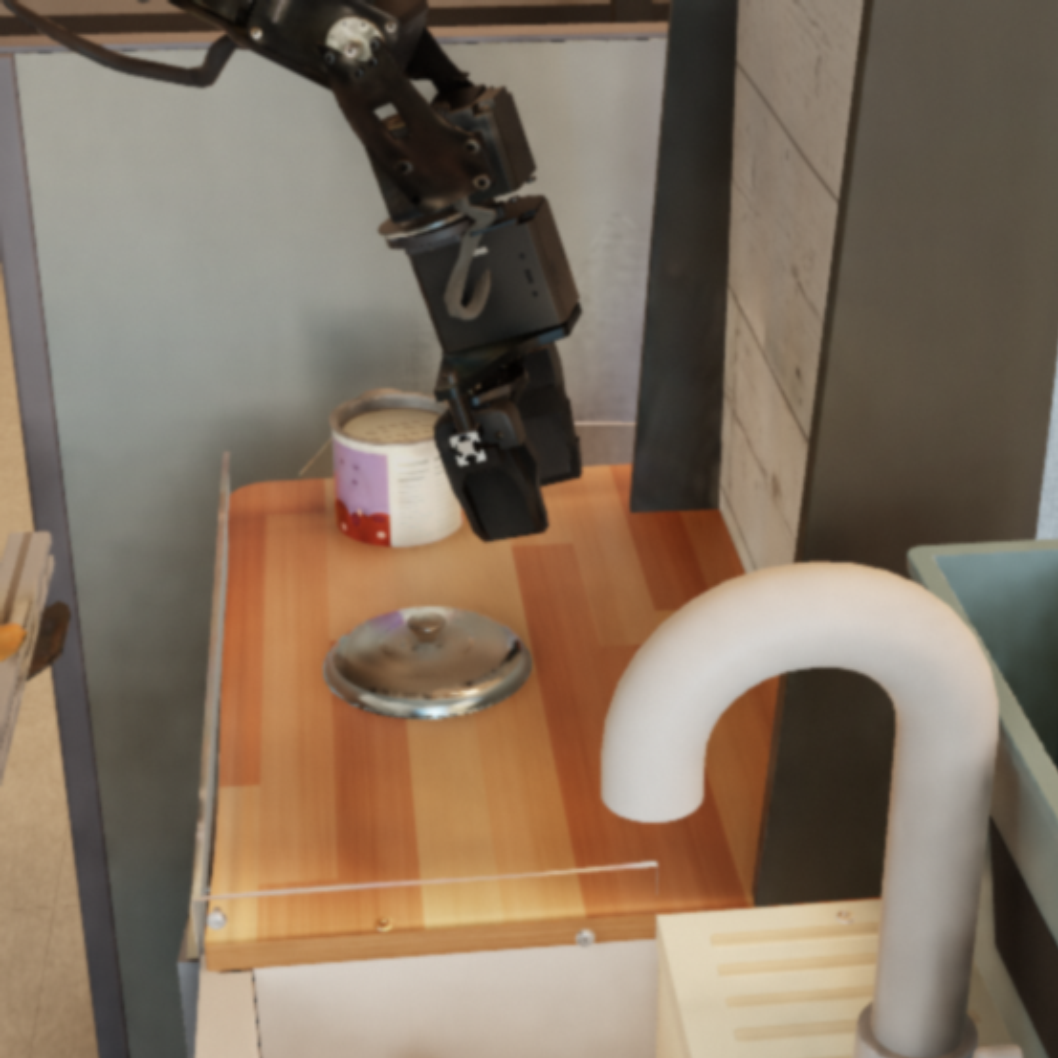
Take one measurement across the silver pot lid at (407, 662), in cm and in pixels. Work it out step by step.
Actual span: about 9.0 cm
Endpoints: (323, 662), (531, 662)
Apparent span = 531 - 323 = 208 px
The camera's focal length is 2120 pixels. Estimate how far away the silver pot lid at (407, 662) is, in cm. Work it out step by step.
Depth = focal length * actual span / apparent span = 2120 * 9.0 / 208 = 91.7 cm
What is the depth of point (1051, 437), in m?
1.272
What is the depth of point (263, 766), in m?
0.856
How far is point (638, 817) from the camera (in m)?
0.539
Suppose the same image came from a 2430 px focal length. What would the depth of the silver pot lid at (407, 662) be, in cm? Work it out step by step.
Depth = focal length * actual span / apparent span = 2430 * 9.0 / 208 = 105.1 cm
